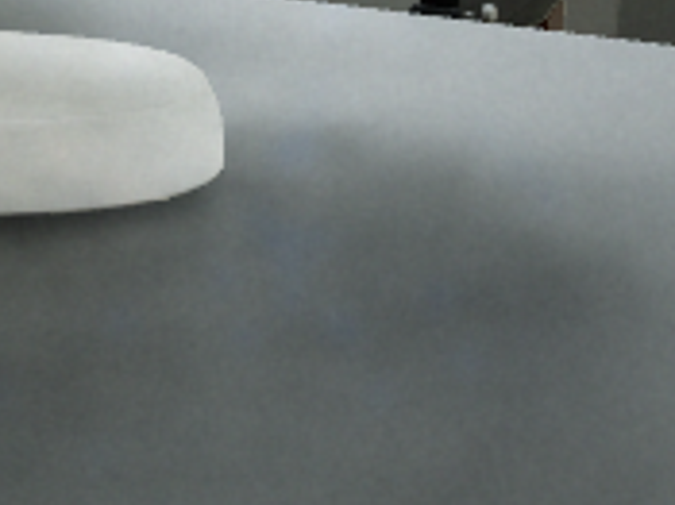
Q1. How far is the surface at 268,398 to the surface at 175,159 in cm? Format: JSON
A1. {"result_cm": 12}

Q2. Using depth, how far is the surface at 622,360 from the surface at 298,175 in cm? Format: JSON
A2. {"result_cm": 13}

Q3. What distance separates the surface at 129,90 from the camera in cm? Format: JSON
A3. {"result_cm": 44}

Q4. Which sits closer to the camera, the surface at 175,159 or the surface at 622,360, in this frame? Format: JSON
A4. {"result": "surface at 622,360"}

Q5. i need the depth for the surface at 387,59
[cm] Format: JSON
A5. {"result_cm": 64}

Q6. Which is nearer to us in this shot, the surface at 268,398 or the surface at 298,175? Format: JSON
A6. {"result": "surface at 268,398"}

